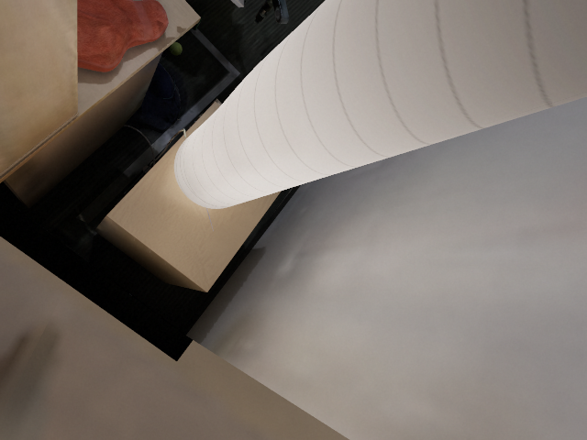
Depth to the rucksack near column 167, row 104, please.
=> 72.8 inches
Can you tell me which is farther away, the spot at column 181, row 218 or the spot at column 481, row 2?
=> The spot at column 181, row 218
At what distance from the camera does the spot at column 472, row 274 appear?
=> 30.9 inches
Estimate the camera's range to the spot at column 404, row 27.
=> 14.4 inches
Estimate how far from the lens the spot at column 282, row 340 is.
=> 44.7 inches
